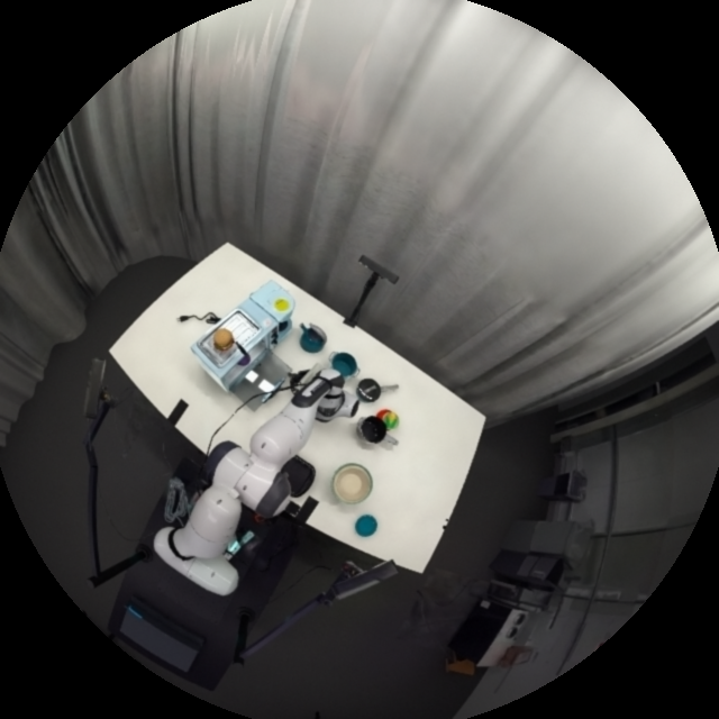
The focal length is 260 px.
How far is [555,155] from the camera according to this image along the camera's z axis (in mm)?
476

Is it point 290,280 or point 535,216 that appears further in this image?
point 290,280

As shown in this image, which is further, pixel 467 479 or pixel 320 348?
pixel 467 479

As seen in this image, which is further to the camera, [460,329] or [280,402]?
[460,329]

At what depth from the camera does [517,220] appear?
2.383ft

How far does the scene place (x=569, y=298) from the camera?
2.461 feet

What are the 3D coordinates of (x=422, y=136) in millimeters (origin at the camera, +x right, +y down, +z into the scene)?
(227, -798, 663)

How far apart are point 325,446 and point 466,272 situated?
3.142 feet

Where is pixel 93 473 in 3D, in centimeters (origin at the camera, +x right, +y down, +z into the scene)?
(-77.7, 33.3, 41.0)

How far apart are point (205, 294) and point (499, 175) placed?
1403mm

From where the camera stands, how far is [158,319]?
990mm

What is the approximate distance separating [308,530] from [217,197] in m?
2.36

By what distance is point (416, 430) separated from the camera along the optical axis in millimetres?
1179

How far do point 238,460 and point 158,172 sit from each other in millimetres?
2130

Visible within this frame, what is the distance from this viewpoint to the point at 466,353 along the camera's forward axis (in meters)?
1.29

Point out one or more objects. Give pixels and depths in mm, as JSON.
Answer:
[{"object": "grey metal baking tray", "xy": [247, 328], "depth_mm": 922}, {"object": "teal pot", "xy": [343, 361], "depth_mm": 1205}, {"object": "beige bowl", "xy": [349, 487], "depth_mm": 944}, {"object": "light blue toaster oven", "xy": [276, 306], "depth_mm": 983}, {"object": "black pot", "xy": [372, 427], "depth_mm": 1120}]

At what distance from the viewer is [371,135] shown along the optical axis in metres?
0.77

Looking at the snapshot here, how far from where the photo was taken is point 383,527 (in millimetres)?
945
